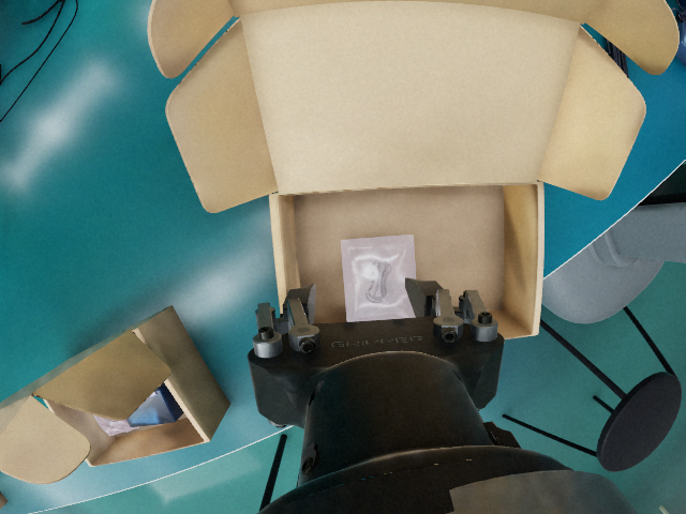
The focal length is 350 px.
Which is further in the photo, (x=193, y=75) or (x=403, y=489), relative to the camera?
(x=193, y=75)

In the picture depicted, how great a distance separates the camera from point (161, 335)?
23.5cm

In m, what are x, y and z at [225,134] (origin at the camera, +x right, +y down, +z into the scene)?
(-0.052, -0.054, 0.144)

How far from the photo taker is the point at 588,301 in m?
0.76

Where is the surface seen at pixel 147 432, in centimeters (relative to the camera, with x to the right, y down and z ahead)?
(-19.2, 17.2, 28.2)

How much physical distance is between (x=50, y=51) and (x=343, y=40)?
329 millimetres

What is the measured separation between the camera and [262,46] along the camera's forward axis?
0.428 ft

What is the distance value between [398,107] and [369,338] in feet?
0.35

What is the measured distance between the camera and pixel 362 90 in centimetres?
14.9

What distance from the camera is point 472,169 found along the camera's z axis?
0.18m

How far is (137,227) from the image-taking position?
0.26 m

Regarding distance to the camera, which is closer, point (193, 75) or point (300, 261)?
point (193, 75)

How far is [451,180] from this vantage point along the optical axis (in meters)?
0.19

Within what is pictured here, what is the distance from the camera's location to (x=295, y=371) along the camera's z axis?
108 millimetres

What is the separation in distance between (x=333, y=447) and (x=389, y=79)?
14.5 cm

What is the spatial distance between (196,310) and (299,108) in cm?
18.7

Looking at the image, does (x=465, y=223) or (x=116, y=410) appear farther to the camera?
(x=465, y=223)

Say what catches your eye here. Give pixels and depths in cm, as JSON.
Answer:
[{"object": "stool", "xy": [659, 391], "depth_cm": 57.0}, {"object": "brown cardboard box", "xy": [138, 363], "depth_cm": 18.4}]
